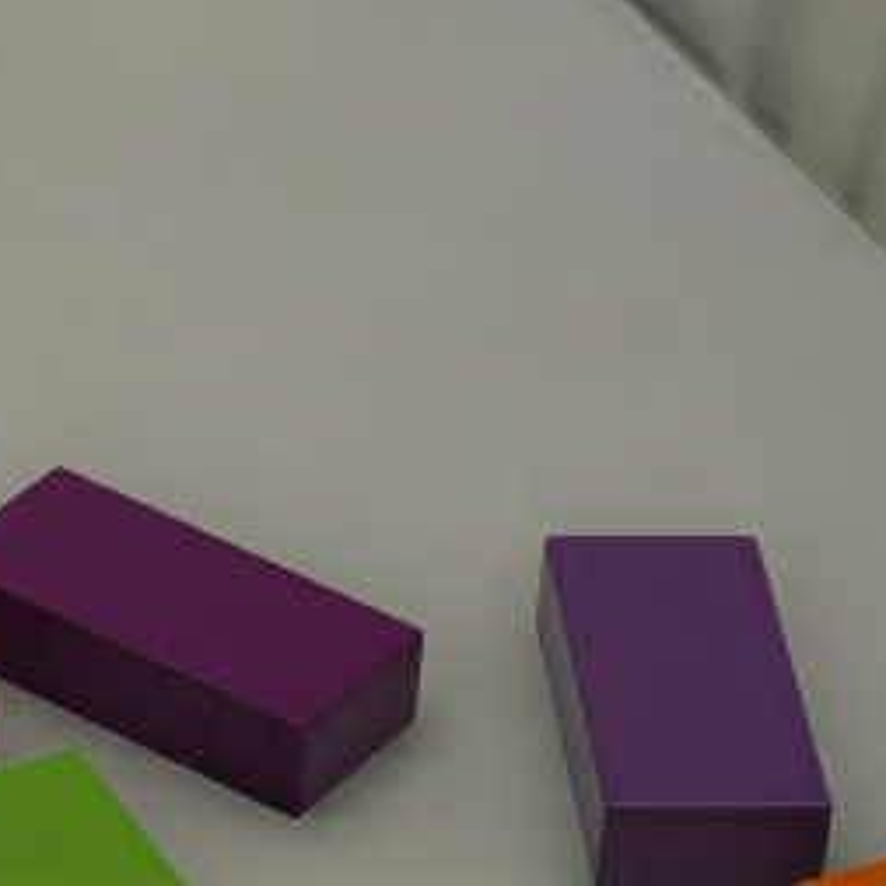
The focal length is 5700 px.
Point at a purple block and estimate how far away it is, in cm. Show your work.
Pixel: (705, 796)
Edge pixels: (560, 735), (798, 682)
Size in the image = √((798 − 560)² + (735 − 682)²) = 244 px
Actual size ≈ 3.0 cm
Depth = focal length × actual size ÷ size in the image = 5700 × 3.0 ÷ 244 = 70.1 cm
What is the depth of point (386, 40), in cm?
87.6
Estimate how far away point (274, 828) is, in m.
0.710
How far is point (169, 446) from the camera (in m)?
0.781
